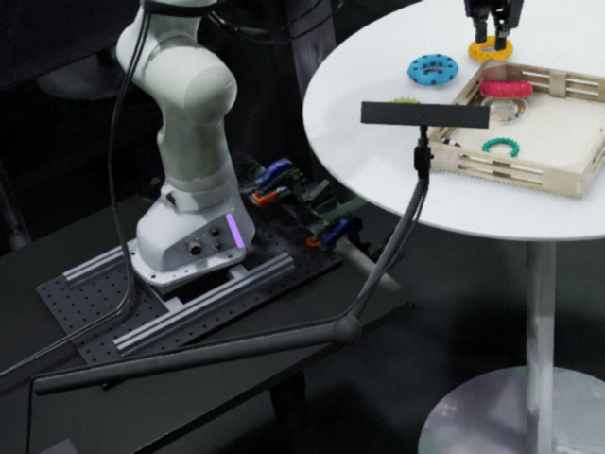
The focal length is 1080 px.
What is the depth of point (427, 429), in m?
2.764
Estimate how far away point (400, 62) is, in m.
2.164
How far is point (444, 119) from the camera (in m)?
1.470
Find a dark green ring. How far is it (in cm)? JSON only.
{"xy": [512, 144], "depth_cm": 186.5}
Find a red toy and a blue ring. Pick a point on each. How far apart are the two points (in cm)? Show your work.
Red toy: at (509, 92), depth ≈ 192.7 cm
Blue ring: at (446, 61), depth ≈ 209.2 cm
Difference across the image ≈ 12.2 cm
Depth difference = 209.2 − 192.7 = 16.5 cm
Total distance = √(difference across the image² + depth difference²) = √(12.2² + 16.5²) = 20.5 cm
